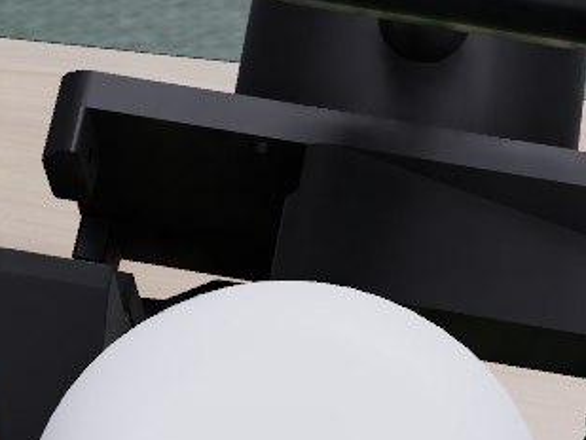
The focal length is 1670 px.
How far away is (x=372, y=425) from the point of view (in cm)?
12.7

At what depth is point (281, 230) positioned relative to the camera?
0.233 metres

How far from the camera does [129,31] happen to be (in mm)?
1485

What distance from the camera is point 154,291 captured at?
584 mm

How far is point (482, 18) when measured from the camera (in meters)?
0.168

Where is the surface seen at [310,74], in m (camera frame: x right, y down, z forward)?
(0.003, -0.022, 0.249)

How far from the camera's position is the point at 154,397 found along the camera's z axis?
128 mm

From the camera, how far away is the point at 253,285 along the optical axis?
0.138m

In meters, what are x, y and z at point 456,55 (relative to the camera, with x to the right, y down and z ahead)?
(0.024, -0.024, 0.246)

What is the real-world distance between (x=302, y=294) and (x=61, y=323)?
97 millimetres

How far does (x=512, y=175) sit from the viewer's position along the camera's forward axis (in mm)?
233

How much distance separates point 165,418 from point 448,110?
0.408 feet

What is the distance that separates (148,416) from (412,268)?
0.348ft

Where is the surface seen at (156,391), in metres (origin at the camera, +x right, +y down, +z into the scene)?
(-0.010, 0.013, 0.128)

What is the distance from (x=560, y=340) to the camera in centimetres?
22.9
